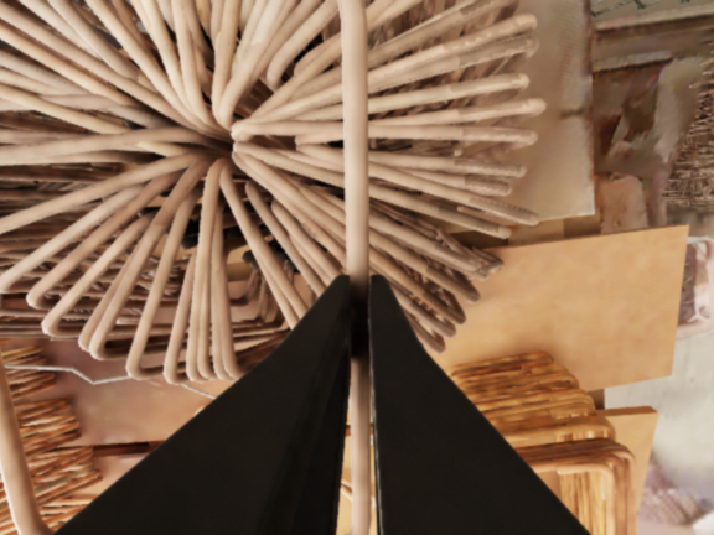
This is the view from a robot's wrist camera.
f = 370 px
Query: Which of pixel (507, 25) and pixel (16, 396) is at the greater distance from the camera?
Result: pixel (16, 396)
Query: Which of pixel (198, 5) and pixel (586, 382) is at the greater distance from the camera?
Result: pixel (586, 382)
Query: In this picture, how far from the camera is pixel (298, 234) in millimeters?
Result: about 140 mm
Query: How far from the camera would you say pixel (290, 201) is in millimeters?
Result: about 139 mm
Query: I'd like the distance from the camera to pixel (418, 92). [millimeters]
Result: about 132 mm
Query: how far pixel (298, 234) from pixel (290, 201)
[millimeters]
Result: about 12 mm
